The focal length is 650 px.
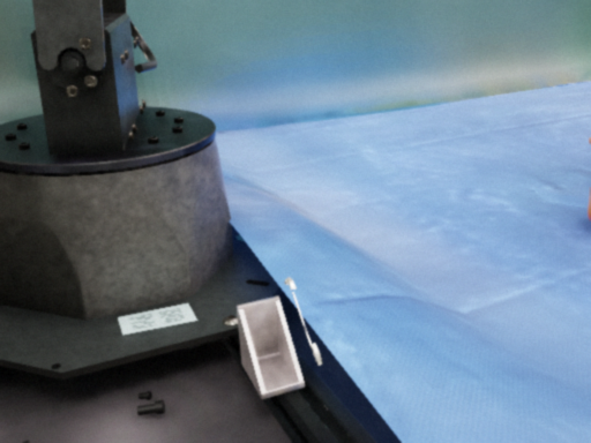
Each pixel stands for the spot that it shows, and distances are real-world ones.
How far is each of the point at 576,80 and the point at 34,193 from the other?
2.921 ft

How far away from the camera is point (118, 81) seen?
0.304 m

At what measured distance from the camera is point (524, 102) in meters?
0.856

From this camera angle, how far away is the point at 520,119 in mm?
769

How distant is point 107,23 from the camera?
0.999 feet

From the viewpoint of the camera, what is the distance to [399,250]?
43.7cm

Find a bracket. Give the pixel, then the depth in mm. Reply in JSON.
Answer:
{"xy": [260, 329], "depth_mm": 278}

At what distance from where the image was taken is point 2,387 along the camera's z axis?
311 mm

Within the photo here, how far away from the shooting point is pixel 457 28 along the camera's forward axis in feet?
2.958

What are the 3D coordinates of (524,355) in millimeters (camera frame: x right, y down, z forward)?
(111, 65, 316)

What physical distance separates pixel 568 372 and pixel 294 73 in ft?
1.910

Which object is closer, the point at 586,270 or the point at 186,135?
the point at 186,135

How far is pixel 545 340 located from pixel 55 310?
243 millimetres

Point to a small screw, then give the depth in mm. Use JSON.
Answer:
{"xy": [157, 410], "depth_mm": 284}

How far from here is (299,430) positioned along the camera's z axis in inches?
10.48

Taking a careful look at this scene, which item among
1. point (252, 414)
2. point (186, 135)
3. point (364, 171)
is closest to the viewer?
point (252, 414)

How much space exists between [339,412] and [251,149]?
45.8 centimetres

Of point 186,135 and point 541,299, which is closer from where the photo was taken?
point 186,135

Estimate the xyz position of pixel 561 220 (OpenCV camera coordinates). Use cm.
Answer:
(19.4, 0.0, 47.7)
